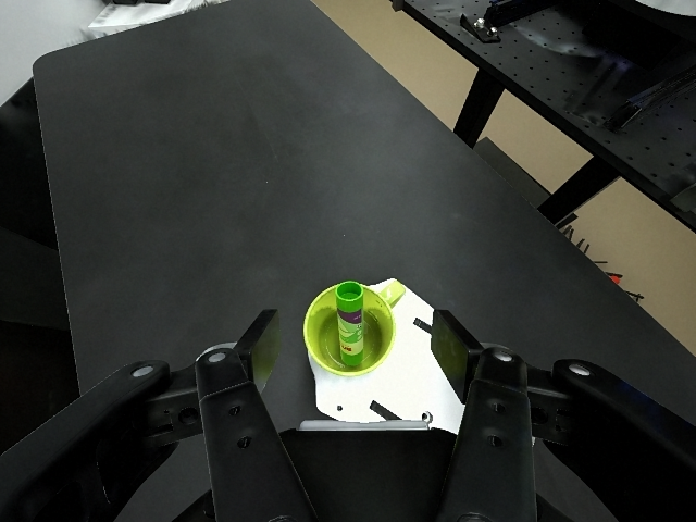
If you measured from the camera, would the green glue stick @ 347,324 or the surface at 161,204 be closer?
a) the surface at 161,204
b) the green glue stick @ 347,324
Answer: b
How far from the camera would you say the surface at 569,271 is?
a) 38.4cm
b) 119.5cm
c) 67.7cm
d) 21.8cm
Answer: a
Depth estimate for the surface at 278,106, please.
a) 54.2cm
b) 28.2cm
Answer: a
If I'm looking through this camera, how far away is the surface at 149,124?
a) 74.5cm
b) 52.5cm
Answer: b
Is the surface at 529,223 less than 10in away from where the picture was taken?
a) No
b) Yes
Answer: a
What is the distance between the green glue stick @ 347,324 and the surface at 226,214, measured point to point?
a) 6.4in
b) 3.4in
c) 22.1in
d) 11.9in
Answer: d
